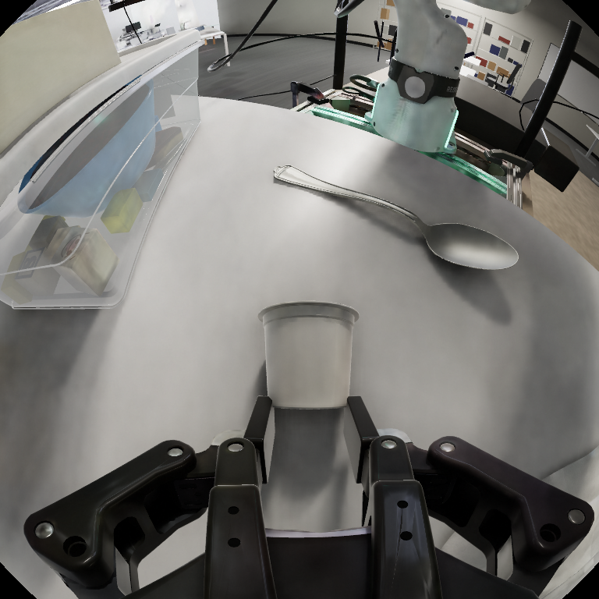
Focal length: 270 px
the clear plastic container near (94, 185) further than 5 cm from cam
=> Yes
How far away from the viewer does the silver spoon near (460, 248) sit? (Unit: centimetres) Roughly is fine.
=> 19 cm
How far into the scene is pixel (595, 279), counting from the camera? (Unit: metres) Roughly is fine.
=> 0.19 m
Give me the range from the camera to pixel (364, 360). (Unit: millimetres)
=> 152 mm
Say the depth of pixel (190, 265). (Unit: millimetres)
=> 183 mm
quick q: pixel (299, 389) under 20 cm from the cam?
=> Yes
